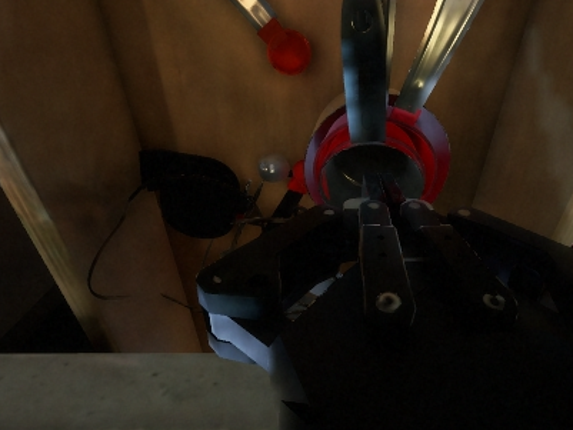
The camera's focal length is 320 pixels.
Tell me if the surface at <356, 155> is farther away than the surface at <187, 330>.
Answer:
No
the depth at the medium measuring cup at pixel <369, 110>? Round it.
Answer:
15 centimetres
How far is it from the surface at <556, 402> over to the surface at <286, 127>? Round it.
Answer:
20 centimetres
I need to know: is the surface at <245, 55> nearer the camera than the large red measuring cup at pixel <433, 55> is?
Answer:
No
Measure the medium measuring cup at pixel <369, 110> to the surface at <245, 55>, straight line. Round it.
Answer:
9 centimetres
